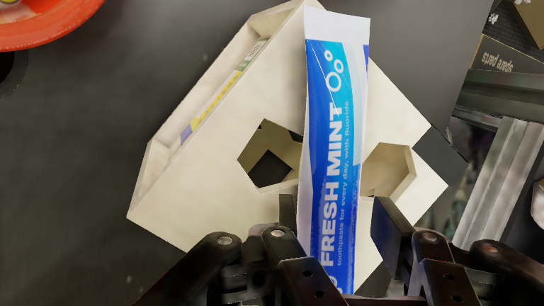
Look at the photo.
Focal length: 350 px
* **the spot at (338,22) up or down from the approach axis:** Up.
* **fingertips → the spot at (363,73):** 7 cm.
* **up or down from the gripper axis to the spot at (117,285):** Down.
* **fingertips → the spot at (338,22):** 9 cm.
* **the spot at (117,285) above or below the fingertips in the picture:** Below.
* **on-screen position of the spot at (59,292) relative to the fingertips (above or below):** Below.
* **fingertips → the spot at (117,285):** 25 cm.
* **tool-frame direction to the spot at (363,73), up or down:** Up.
